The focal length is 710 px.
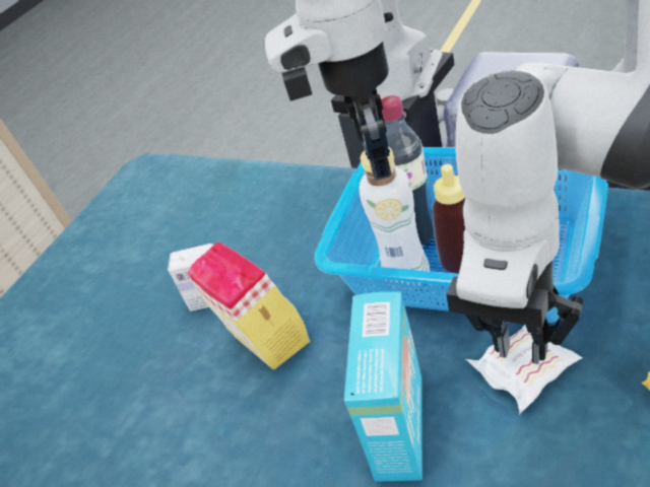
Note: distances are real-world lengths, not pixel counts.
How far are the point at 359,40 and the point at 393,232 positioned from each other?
0.916 ft

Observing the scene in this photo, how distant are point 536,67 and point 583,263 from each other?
0.879 feet

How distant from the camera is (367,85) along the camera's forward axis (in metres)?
0.770

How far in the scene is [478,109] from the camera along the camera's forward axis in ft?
1.952

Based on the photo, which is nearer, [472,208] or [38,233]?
[472,208]

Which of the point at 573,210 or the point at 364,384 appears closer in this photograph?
the point at 364,384

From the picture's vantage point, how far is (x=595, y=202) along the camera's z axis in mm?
898

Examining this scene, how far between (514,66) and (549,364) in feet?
2.240

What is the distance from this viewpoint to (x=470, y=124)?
1.957ft

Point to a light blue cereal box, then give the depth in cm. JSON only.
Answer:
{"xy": [374, 407], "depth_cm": 70.3}

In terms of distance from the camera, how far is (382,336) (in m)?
0.746

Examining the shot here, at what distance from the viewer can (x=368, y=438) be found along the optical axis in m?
0.744

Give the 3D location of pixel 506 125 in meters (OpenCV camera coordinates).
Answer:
(0.148, -0.096, 0.579)

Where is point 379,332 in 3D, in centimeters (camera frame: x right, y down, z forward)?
(5.7, 9.4, 75.1)

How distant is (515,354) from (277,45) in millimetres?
449

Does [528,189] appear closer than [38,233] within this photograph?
Yes

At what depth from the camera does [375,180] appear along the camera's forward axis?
878 millimetres

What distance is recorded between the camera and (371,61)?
29.78 inches
